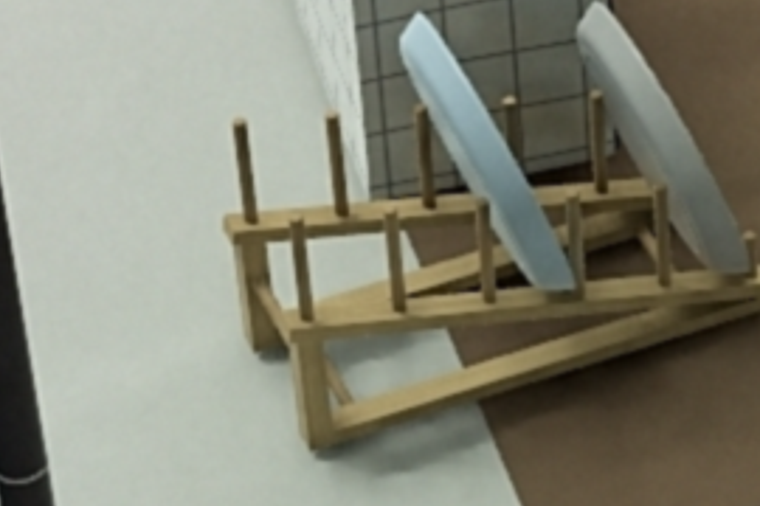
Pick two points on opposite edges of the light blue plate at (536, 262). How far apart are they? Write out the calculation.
True size: about 17.6 cm
Edges: (408, 27), (557, 289)
Size in the image = sqrt((557 - 408)^2 + (289 - 27)^2) = 301 px
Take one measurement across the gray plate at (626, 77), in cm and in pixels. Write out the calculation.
True size: about 17.7 cm
Edges: (585, 15), (732, 272)
Size in the image = sqrt((732 - 585)^2 + (272 - 15)^2) = 296 px
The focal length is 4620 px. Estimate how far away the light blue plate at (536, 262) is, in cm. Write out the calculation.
Distance = focal length * true size / size in the image = 4620 * 17.6 / 301 = 270.1 cm
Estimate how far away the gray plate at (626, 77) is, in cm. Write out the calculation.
Distance = focal length * true size / size in the image = 4620 * 17.7 / 296 = 276.3 cm
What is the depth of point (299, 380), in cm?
271.0
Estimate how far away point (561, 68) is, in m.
2.881
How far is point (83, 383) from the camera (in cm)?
279.8
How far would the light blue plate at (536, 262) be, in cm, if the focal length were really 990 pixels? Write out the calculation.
Distance = focal length * true size / size in the image = 990 * 17.6 / 301 = 57.9 cm
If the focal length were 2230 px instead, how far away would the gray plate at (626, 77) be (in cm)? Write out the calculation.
Distance = focal length * true size / size in the image = 2230 * 17.7 / 296 = 133.3 cm
